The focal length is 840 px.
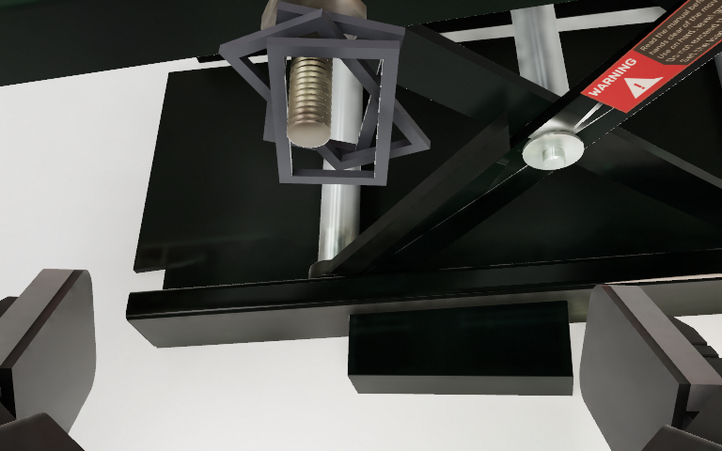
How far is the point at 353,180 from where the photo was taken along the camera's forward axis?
16.9 cm

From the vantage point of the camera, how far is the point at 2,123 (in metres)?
0.625

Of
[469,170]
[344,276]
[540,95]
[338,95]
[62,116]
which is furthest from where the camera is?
[62,116]

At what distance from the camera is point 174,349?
1.634 feet

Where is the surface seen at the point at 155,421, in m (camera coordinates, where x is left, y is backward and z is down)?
(0.116, -0.477, 0.111)

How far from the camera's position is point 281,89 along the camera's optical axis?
0.145 meters

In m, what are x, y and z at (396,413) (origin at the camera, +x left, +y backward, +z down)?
(-0.019, -0.451, 0.101)

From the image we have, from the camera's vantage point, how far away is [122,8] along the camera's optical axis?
10.58 inches

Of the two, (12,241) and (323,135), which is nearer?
(323,135)

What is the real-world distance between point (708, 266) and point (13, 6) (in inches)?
12.95

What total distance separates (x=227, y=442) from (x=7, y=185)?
263 millimetres

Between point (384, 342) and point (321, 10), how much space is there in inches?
12.58

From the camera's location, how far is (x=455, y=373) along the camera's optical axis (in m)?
0.425

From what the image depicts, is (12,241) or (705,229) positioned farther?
(12,241)

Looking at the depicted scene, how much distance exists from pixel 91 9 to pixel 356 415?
26.7 cm

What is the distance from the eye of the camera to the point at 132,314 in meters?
0.465

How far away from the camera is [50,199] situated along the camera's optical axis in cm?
57.7

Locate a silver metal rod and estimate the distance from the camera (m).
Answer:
[303,114], 0.133 m
